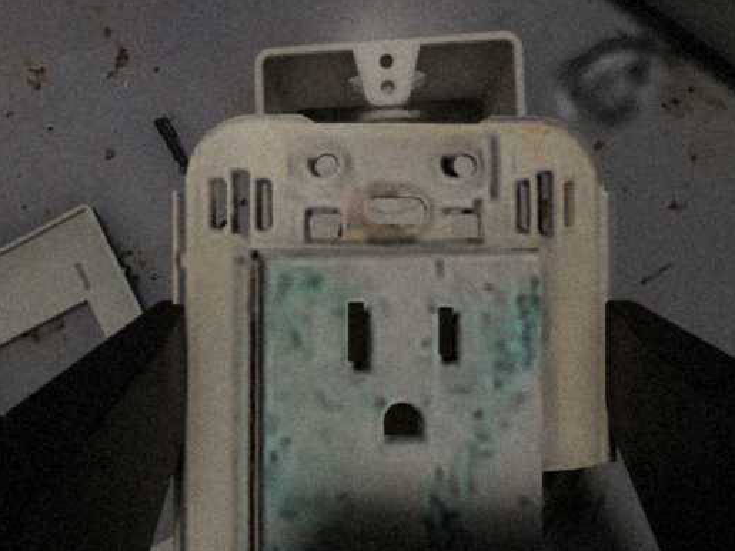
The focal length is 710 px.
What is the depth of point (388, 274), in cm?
9.9
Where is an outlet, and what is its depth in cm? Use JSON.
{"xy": [317, 537], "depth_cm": 9.9}
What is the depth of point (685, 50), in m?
0.20
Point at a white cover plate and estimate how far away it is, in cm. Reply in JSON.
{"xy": [43, 259], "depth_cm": 20.7}
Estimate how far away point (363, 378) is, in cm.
9.9
